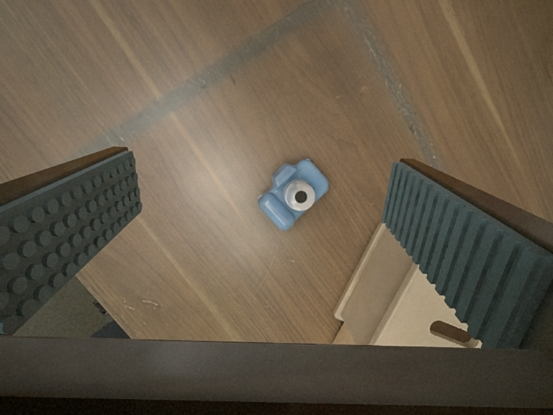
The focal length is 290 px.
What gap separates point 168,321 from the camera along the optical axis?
390 millimetres

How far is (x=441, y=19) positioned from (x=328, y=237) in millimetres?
296

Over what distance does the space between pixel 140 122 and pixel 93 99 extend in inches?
2.14

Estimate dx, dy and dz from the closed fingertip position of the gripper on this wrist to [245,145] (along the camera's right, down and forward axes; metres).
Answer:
(-0.033, -0.064, 0.241)

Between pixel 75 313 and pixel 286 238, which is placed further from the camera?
pixel 75 313

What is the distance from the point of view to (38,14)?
12.23 inches

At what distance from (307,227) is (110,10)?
33.3cm

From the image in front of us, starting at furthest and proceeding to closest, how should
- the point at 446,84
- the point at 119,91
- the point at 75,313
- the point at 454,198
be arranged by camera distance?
1. the point at 75,313
2. the point at 446,84
3. the point at 119,91
4. the point at 454,198

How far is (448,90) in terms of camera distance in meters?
0.36

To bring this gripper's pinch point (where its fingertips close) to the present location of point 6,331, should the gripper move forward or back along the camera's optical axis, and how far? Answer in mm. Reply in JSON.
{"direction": "back", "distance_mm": 64}

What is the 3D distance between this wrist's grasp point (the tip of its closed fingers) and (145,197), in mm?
289

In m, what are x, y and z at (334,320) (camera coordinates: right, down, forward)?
(0.082, 0.161, 0.411)

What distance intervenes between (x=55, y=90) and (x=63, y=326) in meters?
1.35

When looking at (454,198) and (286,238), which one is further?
(286,238)

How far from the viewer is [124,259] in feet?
1.21

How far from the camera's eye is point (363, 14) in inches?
13.31

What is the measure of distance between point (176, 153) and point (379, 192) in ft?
0.86

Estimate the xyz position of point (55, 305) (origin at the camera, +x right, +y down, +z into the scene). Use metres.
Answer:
(-0.960, 0.428, 1.260)

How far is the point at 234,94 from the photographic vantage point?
0.34 m

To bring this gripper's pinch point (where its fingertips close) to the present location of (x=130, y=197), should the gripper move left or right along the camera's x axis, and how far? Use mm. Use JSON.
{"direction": "left", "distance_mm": 43}

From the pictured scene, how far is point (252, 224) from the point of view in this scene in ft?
1.23

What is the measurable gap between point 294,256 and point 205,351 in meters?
0.37

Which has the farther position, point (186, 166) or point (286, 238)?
point (286, 238)

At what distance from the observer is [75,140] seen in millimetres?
338

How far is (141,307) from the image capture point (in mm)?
383

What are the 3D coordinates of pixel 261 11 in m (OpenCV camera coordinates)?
(-0.017, -0.222, 0.328)

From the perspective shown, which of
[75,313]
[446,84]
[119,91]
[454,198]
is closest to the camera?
[454,198]
